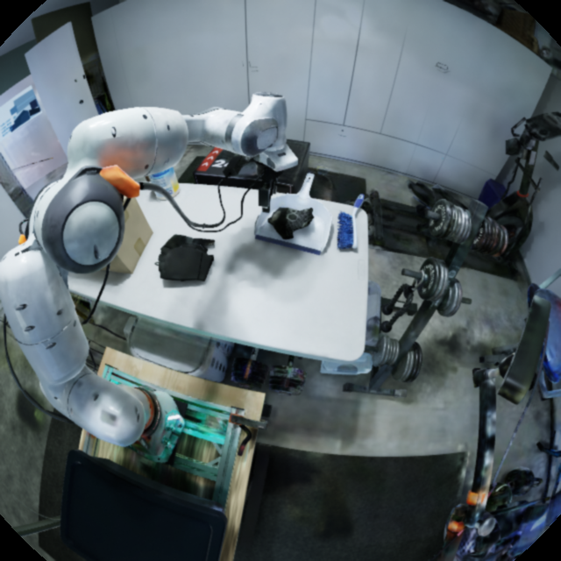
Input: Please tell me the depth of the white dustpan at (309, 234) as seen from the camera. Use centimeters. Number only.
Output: 84.5
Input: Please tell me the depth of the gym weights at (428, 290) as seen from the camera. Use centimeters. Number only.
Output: 81.4
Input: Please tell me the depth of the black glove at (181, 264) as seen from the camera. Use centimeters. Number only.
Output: 72.3
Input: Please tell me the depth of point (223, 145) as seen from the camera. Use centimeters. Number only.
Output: 48.3
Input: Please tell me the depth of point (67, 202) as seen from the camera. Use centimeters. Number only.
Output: 17.5
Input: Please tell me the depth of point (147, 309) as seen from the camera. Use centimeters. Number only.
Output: 69.1
